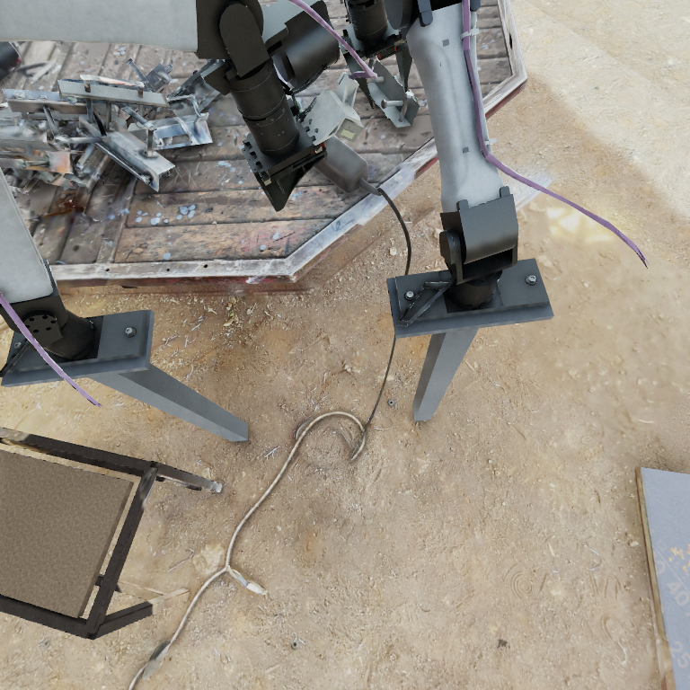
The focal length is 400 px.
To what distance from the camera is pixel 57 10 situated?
0.300 m

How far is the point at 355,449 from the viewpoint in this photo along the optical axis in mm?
1260

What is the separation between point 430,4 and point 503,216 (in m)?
0.226

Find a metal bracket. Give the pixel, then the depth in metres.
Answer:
(174, 133), 0.768 metres

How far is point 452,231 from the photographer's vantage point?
476 mm

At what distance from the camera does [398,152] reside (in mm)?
743

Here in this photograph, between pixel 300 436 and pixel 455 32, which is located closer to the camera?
pixel 455 32

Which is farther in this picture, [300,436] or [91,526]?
[300,436]

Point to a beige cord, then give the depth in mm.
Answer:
(216, 575), 1140 mm

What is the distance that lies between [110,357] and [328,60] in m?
0.492

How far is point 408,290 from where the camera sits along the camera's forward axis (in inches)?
23.09

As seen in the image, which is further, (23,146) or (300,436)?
(300,436)

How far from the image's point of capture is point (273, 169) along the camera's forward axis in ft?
1.665

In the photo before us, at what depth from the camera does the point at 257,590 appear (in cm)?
110.7

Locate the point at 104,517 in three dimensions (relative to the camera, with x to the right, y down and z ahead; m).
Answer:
(-0.489, 0.352, 0.807)

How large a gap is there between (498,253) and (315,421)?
0.926 metres

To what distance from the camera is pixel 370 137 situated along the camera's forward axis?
2.504ft

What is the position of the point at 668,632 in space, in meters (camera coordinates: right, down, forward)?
(0.823, 0.732, 1.008)

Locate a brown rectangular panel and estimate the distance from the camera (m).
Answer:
(49, 529), 0.808 m

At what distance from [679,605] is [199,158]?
1.575m
